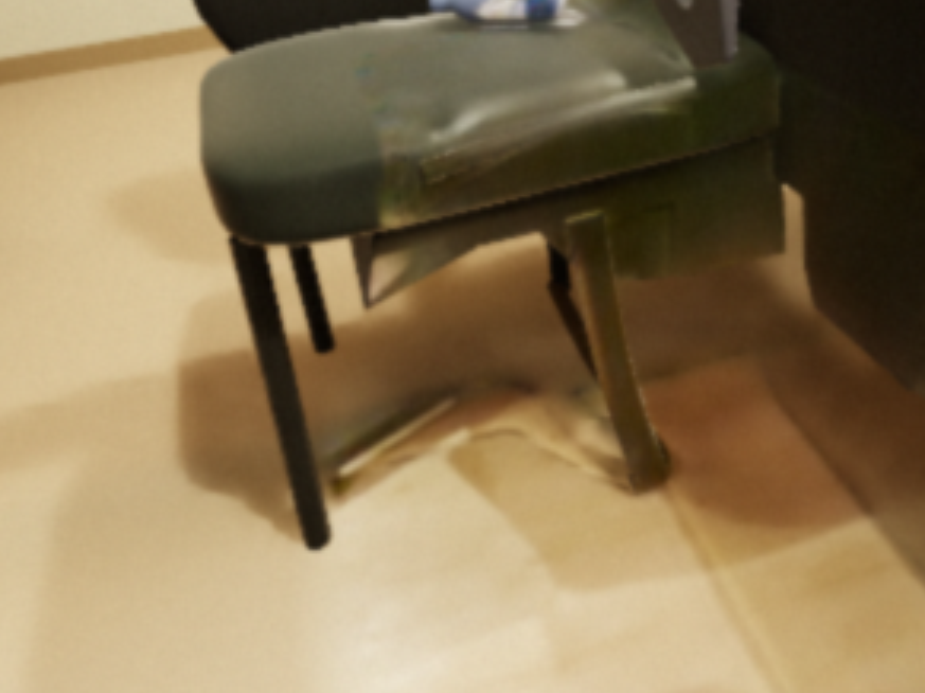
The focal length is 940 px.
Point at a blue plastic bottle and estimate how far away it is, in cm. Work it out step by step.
Location: (551, 1)
Endpoints: (429, 0), (565, 0)
Size in the image = 565 - 429 = 136 px
Actual size ~ 18.1 cm
Distance from the camera = focal length * actual size / size in the image = 940 * 18.1 / 136 = 125.1 cm
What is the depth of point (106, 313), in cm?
161.0
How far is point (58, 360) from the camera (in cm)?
148.6
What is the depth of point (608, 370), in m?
1.02
